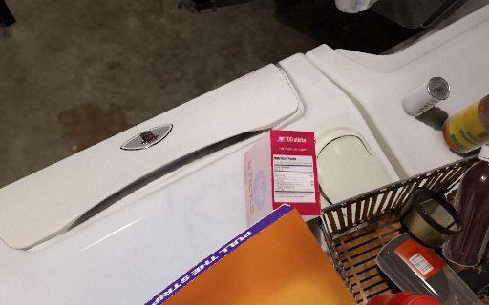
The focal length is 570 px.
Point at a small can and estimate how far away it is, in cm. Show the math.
Position in the image: (435, 87)
Opposite edges: (419, 86), (431, 106)
Apparent size = √((431 − 419)² + (106 − 86)²) = 23 px
True size ≈ 3.9 cm
Depth = focal length × true size ÷ apparent size = 570 × 3.9 ÷ 23 = 96.7 cm
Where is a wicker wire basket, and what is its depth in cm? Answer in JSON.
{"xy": [444, 184], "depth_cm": 92.5}
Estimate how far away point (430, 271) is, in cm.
81.7
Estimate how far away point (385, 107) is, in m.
0.998
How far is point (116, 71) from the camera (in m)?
1.867
